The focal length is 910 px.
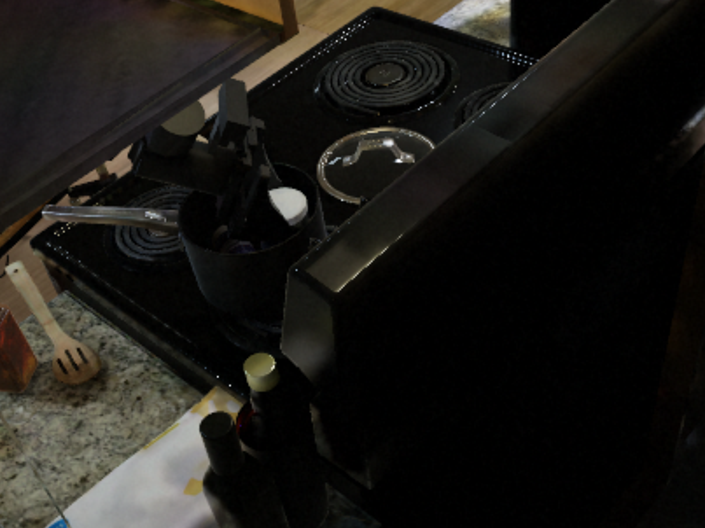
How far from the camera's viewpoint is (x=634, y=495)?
1.912 m

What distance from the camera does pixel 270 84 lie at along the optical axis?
1.507 metres

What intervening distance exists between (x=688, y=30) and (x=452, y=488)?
612 mm

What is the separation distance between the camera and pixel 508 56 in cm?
148.9

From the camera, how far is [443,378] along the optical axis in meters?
0.963

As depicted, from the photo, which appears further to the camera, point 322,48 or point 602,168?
point 322,48

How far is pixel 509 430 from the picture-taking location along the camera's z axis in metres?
1.230

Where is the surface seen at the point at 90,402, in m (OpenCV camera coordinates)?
(-0.332, 0.176, 1.132)

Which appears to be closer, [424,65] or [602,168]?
[602,168]

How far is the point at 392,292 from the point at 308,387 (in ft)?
0.924

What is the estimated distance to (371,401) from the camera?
0.851 meters

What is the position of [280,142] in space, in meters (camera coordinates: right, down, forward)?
(-0.110, -0.187, 1.398)

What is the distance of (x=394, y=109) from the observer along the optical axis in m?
1.489

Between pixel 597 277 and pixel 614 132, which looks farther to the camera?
pixel 597 277

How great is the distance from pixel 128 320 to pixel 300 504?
0.382 meters

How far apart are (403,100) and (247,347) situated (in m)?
0.519

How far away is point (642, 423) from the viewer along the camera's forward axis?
1.760 m
